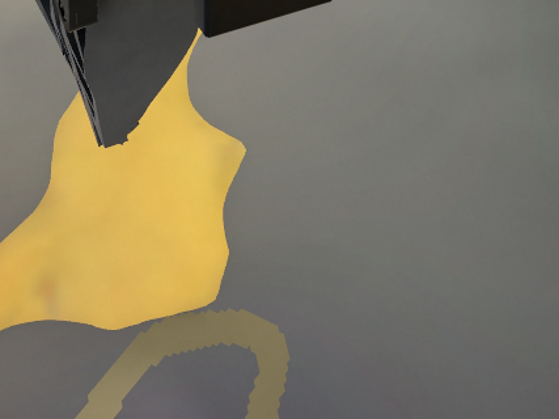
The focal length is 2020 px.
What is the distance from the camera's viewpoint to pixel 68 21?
37.5 centimetres

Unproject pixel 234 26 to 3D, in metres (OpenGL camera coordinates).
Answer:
(-0.007, 0.030, -0.330)

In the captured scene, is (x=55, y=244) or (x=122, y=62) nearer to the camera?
(x=122, y=62)

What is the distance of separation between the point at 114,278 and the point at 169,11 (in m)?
0.08

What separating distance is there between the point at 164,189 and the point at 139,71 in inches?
2.62

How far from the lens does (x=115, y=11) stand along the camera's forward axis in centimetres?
38.7

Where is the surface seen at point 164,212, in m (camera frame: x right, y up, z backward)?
(-0.027, -0.001, -0.467)

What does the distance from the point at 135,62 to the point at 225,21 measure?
8.0 cm

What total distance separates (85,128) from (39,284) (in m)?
0.05

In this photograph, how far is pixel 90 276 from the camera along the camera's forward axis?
0.46 metres

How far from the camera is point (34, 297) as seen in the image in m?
0.46

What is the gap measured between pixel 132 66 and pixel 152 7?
0.061ft

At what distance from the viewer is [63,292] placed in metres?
0.46

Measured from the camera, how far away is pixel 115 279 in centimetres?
45.8

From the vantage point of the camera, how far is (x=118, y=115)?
16.81 inches

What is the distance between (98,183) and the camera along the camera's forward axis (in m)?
0.47

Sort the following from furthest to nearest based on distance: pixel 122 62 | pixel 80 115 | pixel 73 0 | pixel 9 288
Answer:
pixel 80 115
pixel 9 288
pixel 122 62
pixel 73 0

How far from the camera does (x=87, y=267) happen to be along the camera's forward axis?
46.0 cm

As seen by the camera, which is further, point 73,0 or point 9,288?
point 9,288

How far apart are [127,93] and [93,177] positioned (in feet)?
0.21

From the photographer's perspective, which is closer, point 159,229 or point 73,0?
point 73,0

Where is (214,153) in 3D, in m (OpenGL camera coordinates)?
(-0.016, 0.013, -0.481)

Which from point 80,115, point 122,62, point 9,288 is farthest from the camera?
point 80,115
